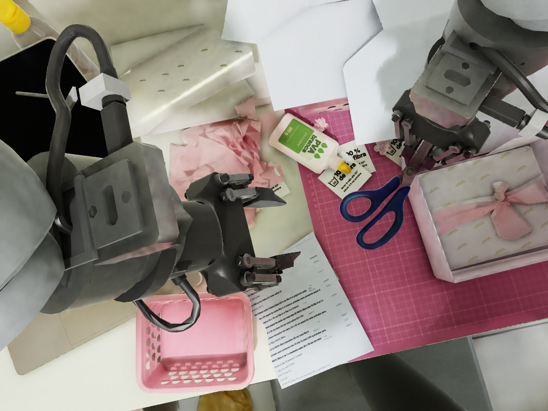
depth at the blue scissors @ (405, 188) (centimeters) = 47.1
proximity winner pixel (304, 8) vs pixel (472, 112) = pixel (472, 112)
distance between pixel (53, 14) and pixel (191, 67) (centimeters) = 19.6
